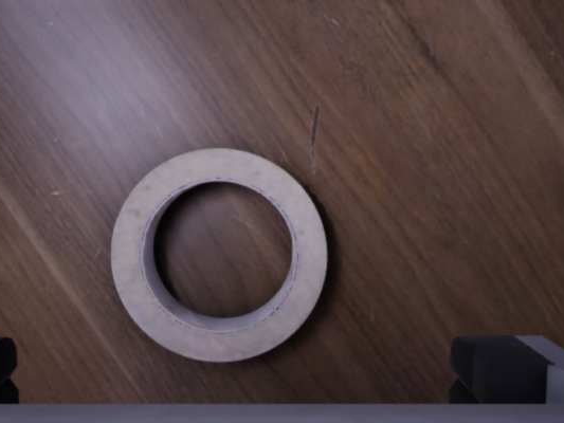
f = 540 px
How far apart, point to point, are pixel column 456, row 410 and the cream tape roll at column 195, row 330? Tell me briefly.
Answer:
Roughly 10.0 inches.
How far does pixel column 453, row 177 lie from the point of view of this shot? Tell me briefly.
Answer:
About 12.1 inches from the camera.
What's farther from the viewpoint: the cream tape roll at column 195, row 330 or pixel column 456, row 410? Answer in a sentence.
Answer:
I think the cream tape roll at column 195, row 330.
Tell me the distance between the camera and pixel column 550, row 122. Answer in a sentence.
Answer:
Its depth is about 12.0 inches.
